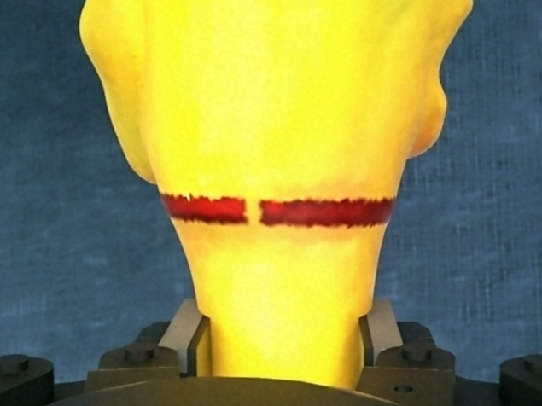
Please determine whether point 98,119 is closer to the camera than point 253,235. no
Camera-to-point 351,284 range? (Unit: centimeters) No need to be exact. 19
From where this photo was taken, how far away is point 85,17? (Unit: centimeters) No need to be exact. 19
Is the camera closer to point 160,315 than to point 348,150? no
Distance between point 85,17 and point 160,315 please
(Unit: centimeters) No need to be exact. 18
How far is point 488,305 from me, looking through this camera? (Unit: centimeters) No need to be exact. 35
